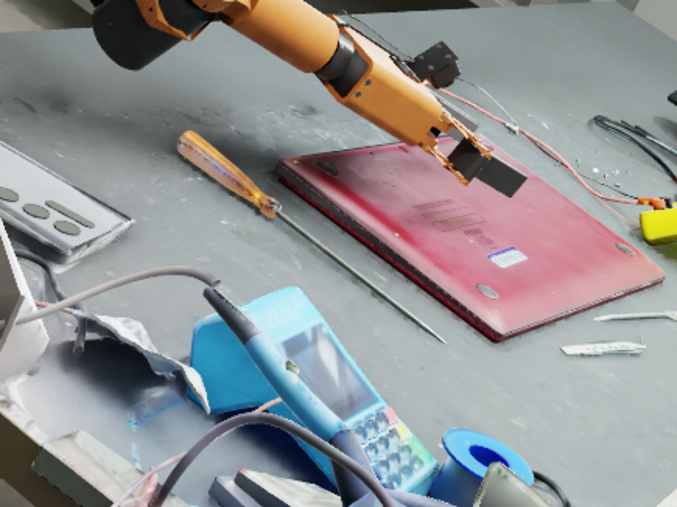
The estimated distance from point <196, 5> to the phone at pixel <31, 218> is 0.21 m.
Comparing the phone at pixel <31, 218> and the soldering iron at pixel <290, 389>, the smaller distance from the camera belongs to the soldering iron.
The distance from point <648, 132> to the soldering iron at pixel <290, 389> is 1.15 m.
Comparing how far point <648, 132> and point <484, 484> are from the camera, the farther is point <648, 132>.
Point <196, 5> sits 1.34 m from the camera.
The distance from the camera to point <30, 311> comes out to 1.03 m.
